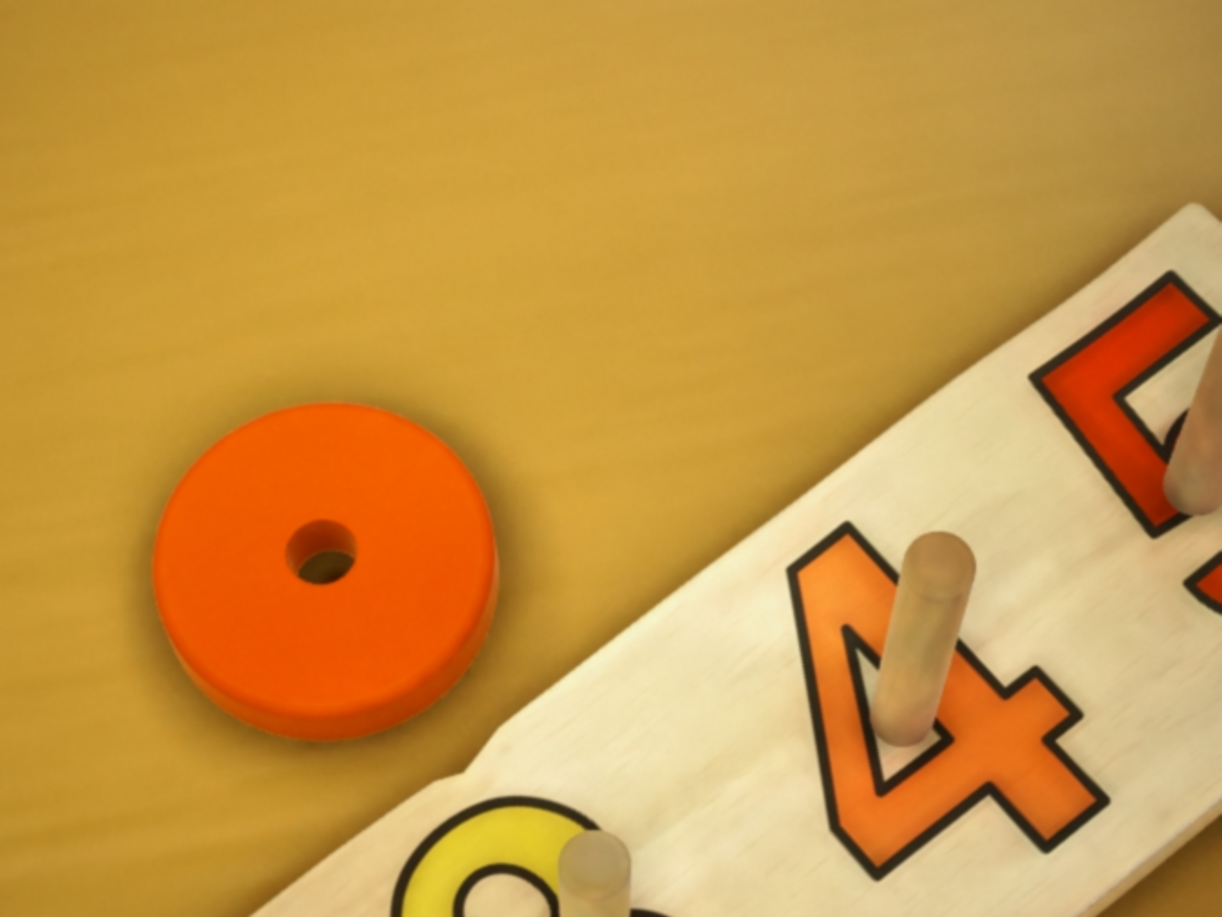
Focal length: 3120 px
open gripper how much for the orange ring @ [253, 608] (millimetres)? Number only.
=> 37
In this picture, how far from the camera is the orange ring @ [253, 608] (millimetres)? Number only.
=> 335
